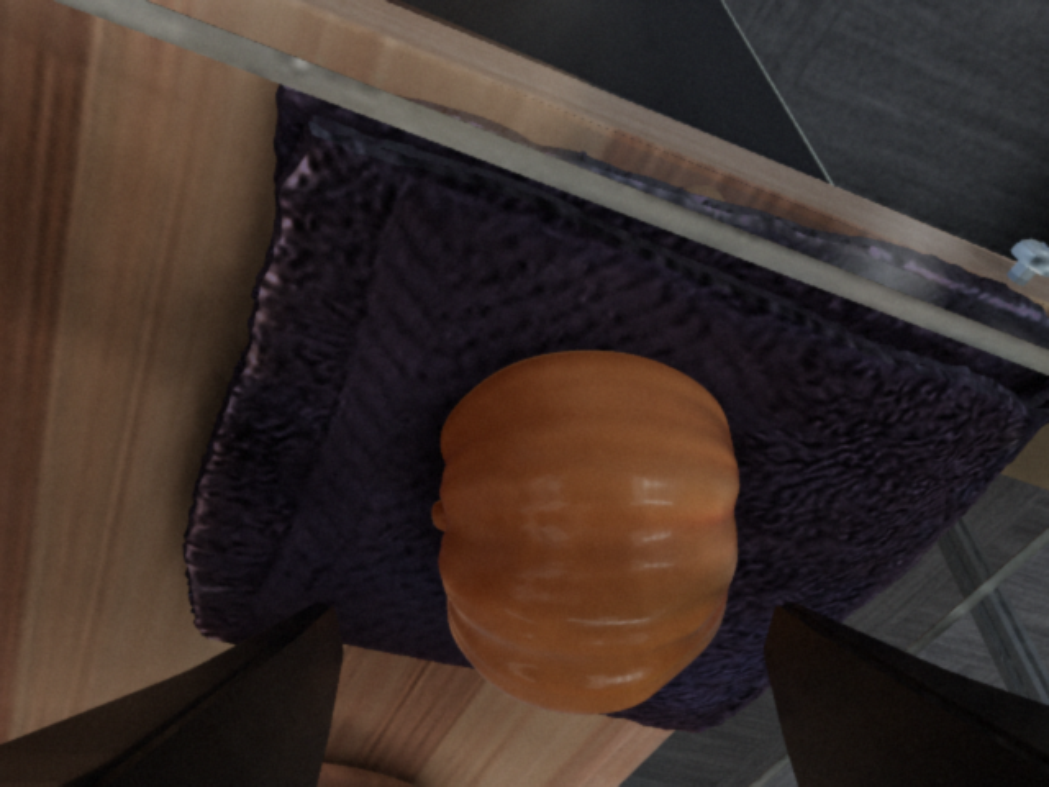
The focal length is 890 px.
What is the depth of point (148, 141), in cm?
11.1
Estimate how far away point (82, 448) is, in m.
0.144
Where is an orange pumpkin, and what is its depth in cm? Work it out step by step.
Pixel: (569, 484)
Endpoints: (585, 350), (585, 714)
Apparent span = 714 - 350 = 364 px
Physical span ≈ 5.0 cm
Distance = focal length * physical span / apparent span = 890 * 5.0 / 364 = 12.2 cm
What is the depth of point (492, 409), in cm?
12.0
